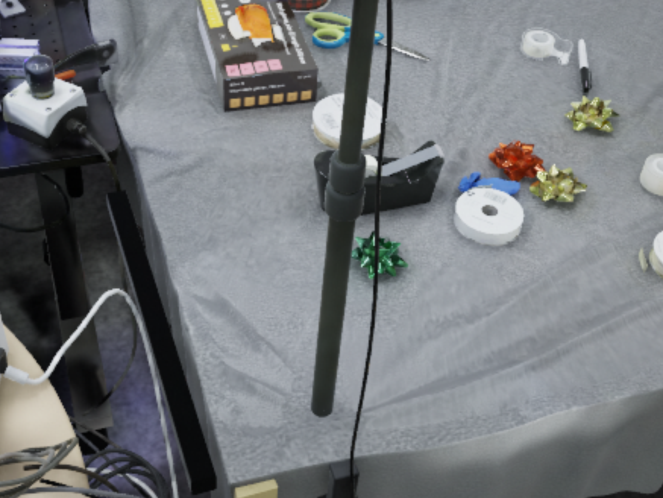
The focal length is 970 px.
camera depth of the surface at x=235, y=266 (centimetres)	112
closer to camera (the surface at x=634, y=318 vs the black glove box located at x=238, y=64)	surface at x=634, y=318
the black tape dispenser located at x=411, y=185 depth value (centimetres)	118
